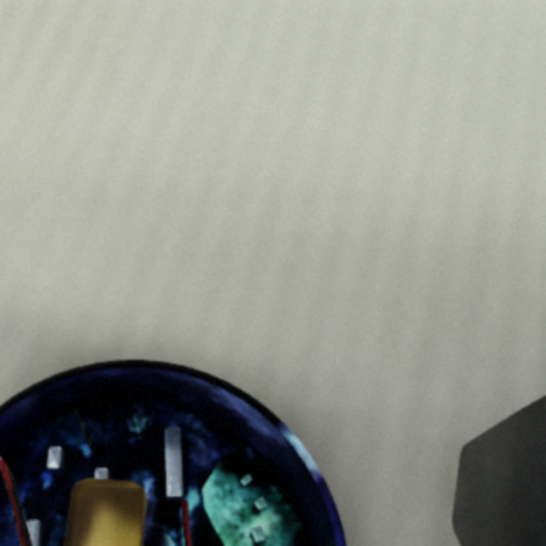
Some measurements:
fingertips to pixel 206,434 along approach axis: 2 centimeters
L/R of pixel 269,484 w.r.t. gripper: Right
